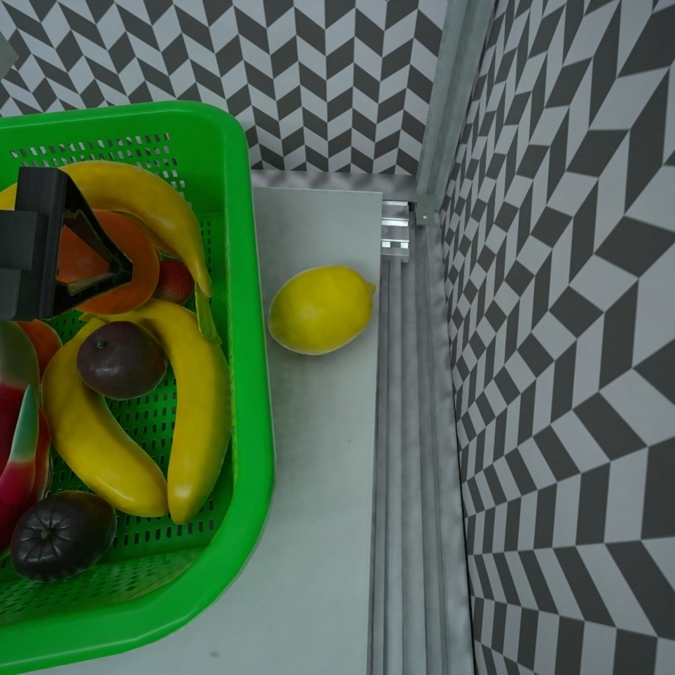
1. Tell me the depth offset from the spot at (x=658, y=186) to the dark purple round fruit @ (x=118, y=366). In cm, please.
The dark purple round fruit @ (x=118, y=366) is farther from the camera than the spot at (x=658, y=186) by 12.9 cm.
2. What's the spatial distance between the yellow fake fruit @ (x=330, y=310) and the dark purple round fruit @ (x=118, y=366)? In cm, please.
distance from the yellow fake fruit @ (x=330, y=310) to the dark purple round fruit @ (x=118, y=366) is roughly 14.2 cm
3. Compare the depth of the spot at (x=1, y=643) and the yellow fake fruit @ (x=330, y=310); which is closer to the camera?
Depth-wise, of the spot at (x=1, y=643) and the yellow fake fruit @ (x=330, y=310), the nearer is the spot at (x=1, y=643).
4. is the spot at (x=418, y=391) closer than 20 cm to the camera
no
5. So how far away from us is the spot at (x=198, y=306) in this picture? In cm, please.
The distance from the camera to the spot at (x=198, y=306) is 28.8 cm.
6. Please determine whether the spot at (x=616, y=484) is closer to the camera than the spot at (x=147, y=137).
yes
